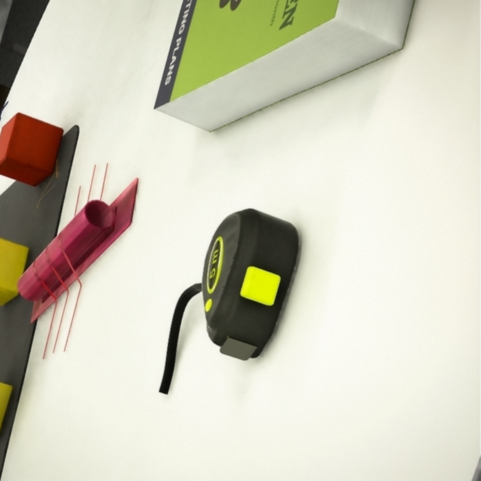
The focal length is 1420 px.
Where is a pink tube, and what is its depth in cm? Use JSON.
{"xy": [71, 259], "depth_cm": 119.3}
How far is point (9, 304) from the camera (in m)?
1.375
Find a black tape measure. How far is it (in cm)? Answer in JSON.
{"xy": [236, 247], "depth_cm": 81.3}
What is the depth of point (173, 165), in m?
1.074
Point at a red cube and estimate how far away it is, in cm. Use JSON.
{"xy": [36, 157], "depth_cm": 137.3}
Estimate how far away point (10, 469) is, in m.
1.207
